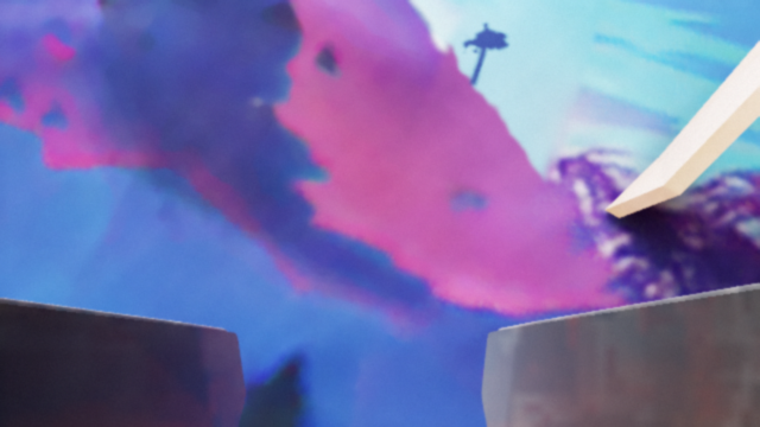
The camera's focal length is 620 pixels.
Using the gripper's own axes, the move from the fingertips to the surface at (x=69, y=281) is 9.7cm left, 5.8cm down and 9.9cm forward.
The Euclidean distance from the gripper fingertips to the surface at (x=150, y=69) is 17.4cm.
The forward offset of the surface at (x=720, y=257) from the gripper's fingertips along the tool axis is 10.2cm.
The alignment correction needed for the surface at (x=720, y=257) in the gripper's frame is 11.1cm right and 5.1cm down.
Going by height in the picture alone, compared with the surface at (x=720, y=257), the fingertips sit lower.
